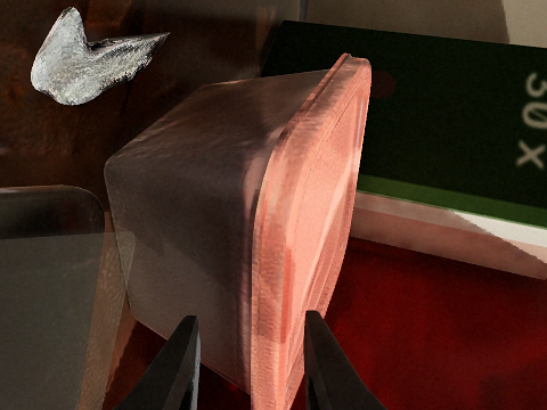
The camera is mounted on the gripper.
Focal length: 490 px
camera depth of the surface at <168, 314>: 163 millimeters.
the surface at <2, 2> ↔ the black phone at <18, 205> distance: 51 millimeters.
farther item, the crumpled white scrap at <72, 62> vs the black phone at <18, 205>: The crumpled white scrap.
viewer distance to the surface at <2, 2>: 102 millimeters.
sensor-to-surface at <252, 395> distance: 146 millimeters.
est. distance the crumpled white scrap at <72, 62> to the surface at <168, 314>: 86 millimeters.
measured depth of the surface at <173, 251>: 143 millimeters.
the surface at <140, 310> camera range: 173 millimeters.
